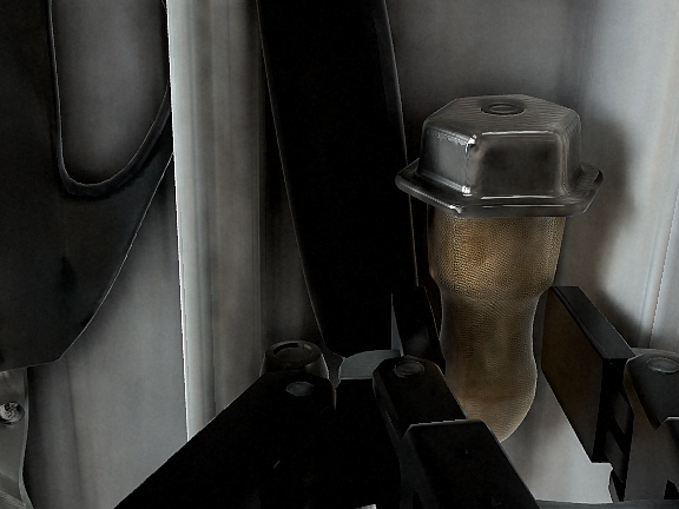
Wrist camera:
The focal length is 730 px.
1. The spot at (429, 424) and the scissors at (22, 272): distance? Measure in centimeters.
11.4
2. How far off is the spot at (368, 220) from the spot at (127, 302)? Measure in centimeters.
7.1
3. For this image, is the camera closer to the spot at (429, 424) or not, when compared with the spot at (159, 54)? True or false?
True
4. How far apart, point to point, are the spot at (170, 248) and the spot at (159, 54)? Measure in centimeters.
4.8
